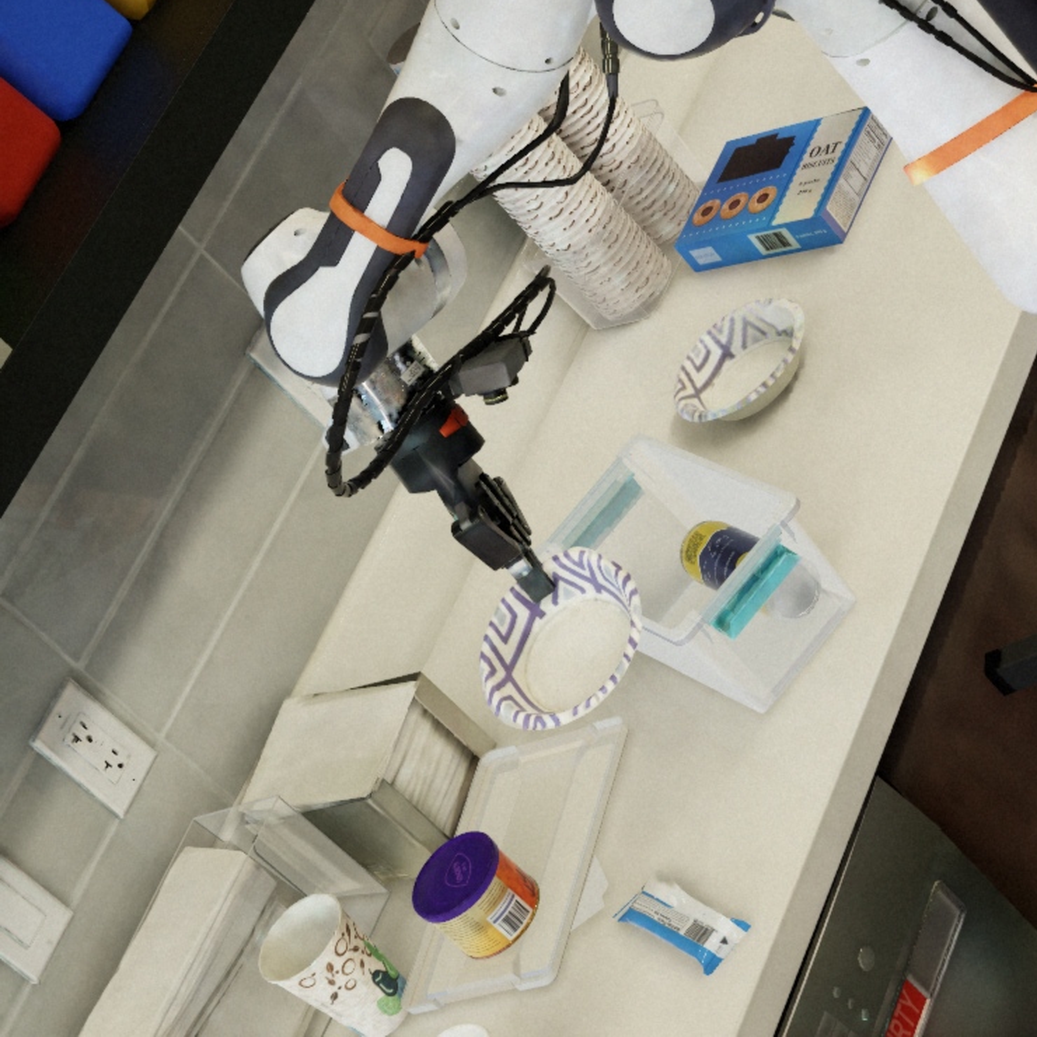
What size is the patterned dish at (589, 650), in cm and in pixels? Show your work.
Physical size ≈ 15.2 cm
Edge pixels: (516, 728), (603, 555)
Size in pixels = √((603 - 516)² + (728 - 555)²) = 194 px
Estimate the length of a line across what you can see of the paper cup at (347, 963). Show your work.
Physical size ≈ 7.3 cm
Edge pixels: (304, 1000), (372, 942)
Size in pixels = √((372 - 304)² + (1000 - 942)²) = 89 px
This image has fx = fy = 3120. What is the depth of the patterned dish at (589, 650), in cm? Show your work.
Distance = focal length × physical size / size in pixels = 3120 × 15.2 / 194 = 244.5 cm
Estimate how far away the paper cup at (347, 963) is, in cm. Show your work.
Distance = focal length × physical size / size in pixels = 3120 × 7.3 / 89 = 255.9 cm
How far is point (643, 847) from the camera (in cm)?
258.7
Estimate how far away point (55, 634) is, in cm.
268.7
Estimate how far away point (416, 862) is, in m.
2.735
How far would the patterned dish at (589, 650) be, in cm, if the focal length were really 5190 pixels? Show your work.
Distance = focal length × physical size / size in pixels = 5190 × 15.2 / 194 = 406.6 cm
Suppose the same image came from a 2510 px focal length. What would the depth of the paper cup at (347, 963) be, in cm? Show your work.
Distance = focal length × physical size / size in pixels = 2510 × 7.3 / 89 = 205.9 cm
